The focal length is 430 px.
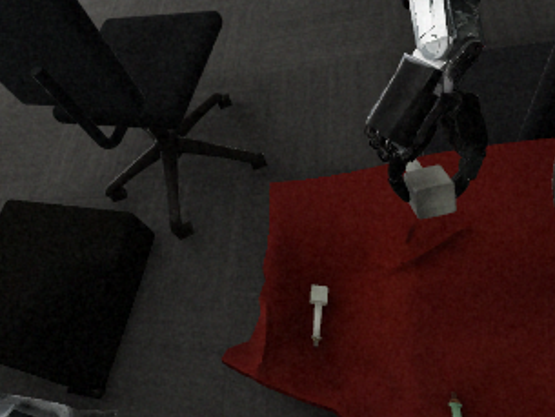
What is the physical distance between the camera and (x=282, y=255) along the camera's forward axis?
1.246m

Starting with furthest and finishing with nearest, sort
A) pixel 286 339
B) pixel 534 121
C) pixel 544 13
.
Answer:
pixel 544 13 → pixel 534 121 → pixel 286 339

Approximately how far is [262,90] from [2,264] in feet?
3.951

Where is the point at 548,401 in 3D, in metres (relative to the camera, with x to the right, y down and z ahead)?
(0.495, 0.355, 0.916)

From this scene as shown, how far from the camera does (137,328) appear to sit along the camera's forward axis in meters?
1.412

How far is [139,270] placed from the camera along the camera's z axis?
1464 millimetres

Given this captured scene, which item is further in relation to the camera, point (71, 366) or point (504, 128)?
point (504, 128)

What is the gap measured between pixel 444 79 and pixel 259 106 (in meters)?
1.346

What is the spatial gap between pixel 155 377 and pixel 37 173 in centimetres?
112.9

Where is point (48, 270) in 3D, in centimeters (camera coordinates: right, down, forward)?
(-77.7, 20.9, 137.4)

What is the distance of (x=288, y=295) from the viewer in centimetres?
120.8

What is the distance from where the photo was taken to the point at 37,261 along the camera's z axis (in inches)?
55.18

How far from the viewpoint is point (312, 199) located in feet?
4.357

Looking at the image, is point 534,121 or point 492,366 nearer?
point 492,366

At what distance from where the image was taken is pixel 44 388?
1.380 metres

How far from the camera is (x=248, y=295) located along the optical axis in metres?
1.389

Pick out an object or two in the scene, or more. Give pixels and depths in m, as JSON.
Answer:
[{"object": "white block-headed rod", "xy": [426, 184], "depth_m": 0.501}, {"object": "black case", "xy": [8, 305], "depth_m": 1.345}]

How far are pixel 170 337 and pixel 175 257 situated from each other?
27.2 centimetres
